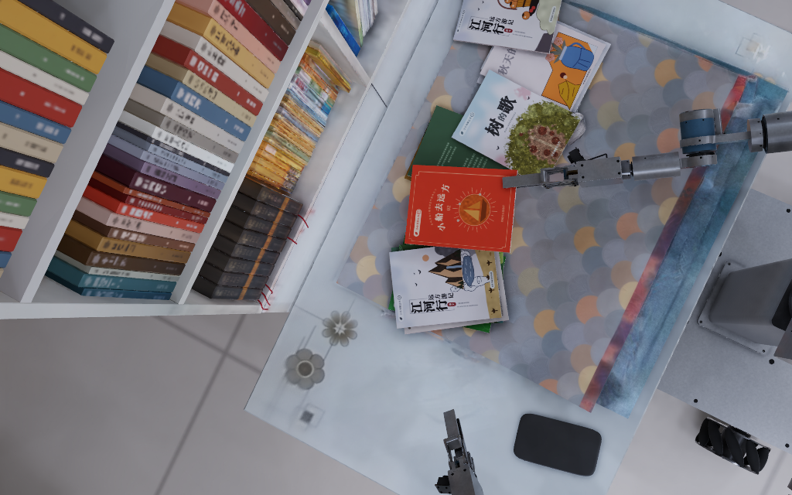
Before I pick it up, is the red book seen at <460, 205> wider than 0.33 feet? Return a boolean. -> true
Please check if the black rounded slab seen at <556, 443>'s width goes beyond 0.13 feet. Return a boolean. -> true
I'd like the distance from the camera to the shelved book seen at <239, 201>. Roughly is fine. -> 4 feet
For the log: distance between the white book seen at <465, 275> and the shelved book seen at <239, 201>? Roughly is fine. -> 2 feet
